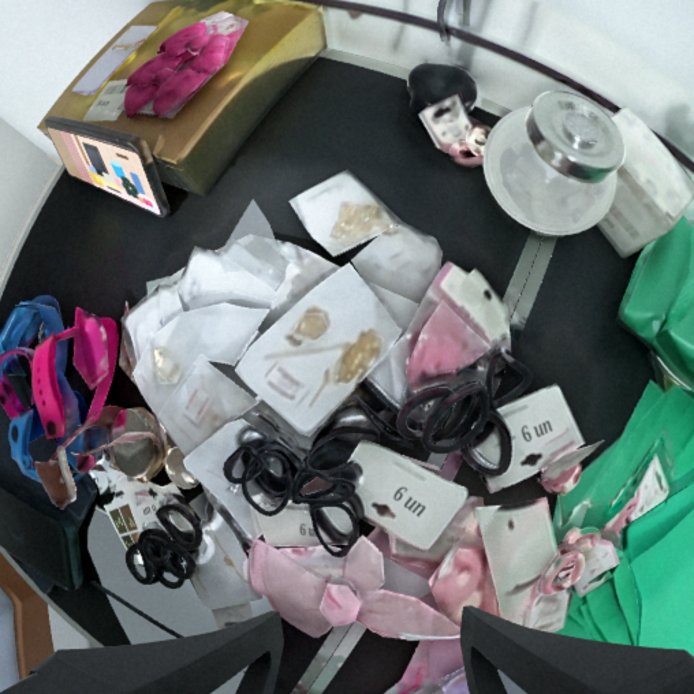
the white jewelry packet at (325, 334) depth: 20.3 cm
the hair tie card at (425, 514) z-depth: 17.5 cm
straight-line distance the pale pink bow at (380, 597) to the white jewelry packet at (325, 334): 15.0 cm
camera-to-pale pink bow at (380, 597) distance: 17.0 cm
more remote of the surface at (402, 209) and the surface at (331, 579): the surface at (402, 209)
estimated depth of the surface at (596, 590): 18.3 cm
